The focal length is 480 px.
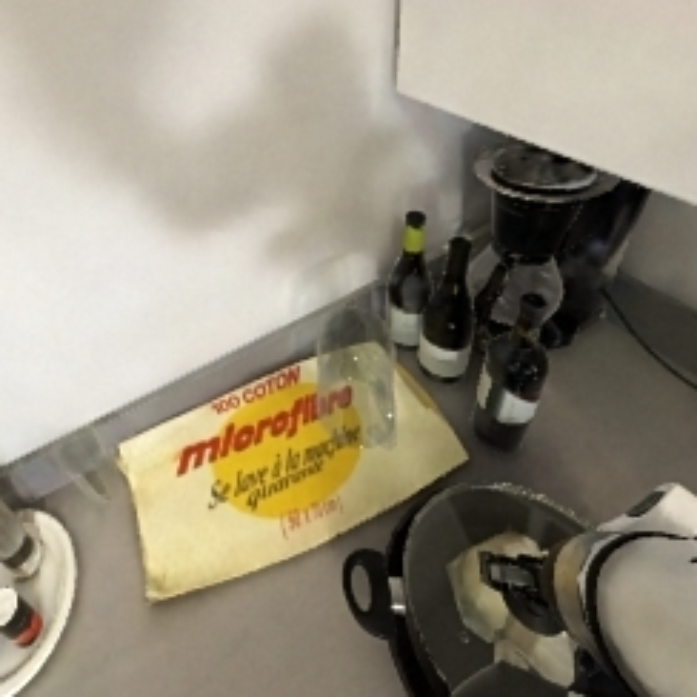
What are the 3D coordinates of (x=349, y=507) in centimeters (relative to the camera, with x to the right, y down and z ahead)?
(-2.7, 20.8, 84.9)

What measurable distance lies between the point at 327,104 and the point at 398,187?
252 millimetres

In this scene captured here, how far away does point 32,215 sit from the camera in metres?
0.475

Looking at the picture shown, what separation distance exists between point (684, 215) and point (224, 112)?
0.725 m

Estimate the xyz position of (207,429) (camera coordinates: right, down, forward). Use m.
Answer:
(-0.265, 0.131, 0.891)

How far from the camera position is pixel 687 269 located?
948 mm

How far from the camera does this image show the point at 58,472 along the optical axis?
2.588 feet

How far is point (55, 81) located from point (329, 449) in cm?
70.6

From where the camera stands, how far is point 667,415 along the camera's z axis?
99.1 centimetres

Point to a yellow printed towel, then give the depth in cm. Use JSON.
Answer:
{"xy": [269, 507], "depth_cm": 83.5}

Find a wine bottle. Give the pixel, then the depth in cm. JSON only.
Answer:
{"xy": [447, 364], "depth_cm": 94.7}

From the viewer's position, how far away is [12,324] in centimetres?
56.1

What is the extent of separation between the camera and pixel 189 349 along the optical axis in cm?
81.3

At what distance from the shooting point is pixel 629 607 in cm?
36.2

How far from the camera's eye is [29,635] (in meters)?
0.686
